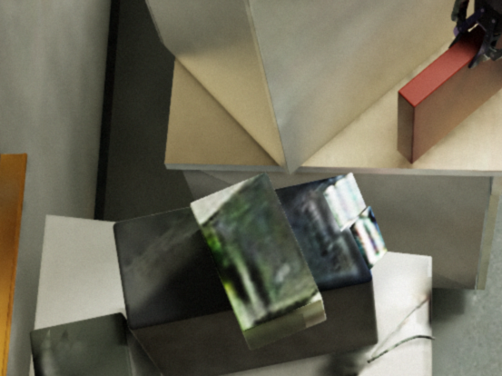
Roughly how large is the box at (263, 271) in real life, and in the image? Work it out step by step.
True size ≈ 24.8 cm
Endpoints: (229, 187), (290, 334)
Size in the image = √((290 - 229)² + (334 - 187)²) = 159 px
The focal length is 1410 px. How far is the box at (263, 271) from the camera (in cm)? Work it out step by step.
Depth = focal length · true size / size in the image = 1410 · 24.8 / 159 = 219.9 cm
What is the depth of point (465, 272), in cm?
313.2
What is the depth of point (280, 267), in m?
2.129
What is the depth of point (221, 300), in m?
2.251
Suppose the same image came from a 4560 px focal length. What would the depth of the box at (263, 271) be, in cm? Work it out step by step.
Depth = focal length · true size / size in the image = 4560 · 24.8 / 159 = 711.2 cm
